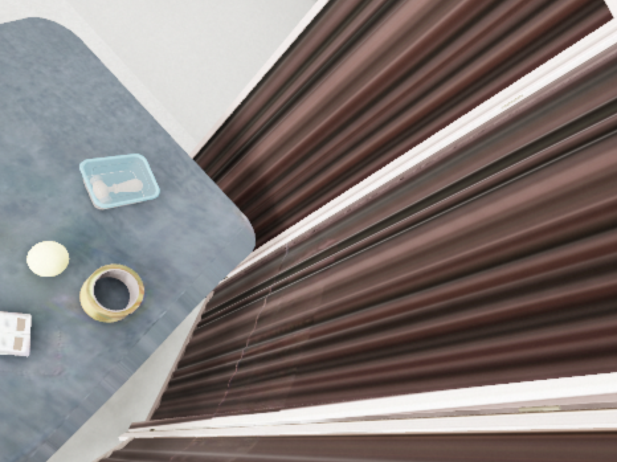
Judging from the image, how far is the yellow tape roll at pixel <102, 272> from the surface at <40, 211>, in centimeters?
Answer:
19.7
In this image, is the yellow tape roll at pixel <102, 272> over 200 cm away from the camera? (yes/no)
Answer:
no
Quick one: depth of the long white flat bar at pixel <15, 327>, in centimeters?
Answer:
77.9
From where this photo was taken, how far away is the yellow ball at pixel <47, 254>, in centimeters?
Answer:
81.5
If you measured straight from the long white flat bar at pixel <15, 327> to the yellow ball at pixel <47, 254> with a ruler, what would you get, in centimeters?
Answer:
14.7
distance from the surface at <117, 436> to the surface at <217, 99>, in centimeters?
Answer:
179.6
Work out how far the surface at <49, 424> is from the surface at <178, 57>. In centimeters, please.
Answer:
209.4
